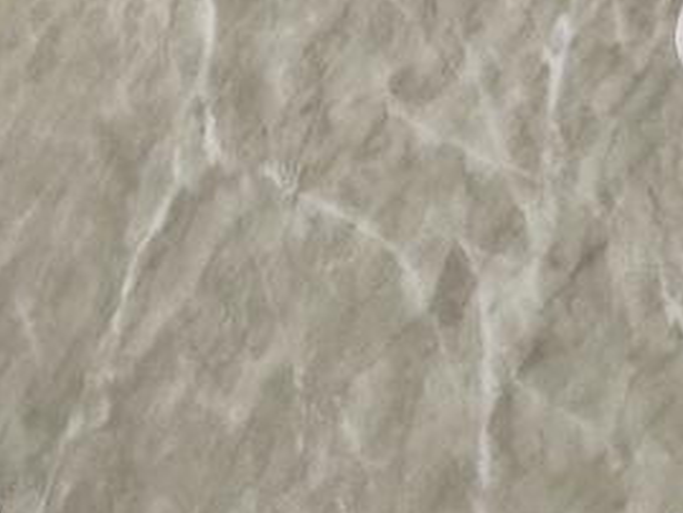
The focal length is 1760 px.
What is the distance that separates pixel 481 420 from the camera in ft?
1.481

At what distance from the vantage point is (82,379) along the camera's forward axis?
0.563m

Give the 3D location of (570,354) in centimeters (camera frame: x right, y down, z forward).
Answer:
(5.7, 2.4, 43.8)

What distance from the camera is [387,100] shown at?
0.505 m

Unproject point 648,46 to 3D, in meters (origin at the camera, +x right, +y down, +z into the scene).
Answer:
(0.078, -0.053, 0.448)

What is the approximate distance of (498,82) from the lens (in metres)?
0.478

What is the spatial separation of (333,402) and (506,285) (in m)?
0.063

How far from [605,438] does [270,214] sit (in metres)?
0.143

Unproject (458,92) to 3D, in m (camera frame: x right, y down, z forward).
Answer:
(0.032, -0.045, 0.487)

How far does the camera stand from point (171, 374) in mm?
535

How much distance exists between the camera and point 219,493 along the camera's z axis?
1.665 ft

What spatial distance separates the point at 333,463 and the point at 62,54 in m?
0.211

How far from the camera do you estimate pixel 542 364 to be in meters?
0.443

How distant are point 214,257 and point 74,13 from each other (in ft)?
0.433

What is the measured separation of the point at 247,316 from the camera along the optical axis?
52.0 cm

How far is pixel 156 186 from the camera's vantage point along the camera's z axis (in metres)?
0.564

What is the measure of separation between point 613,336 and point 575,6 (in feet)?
0.307
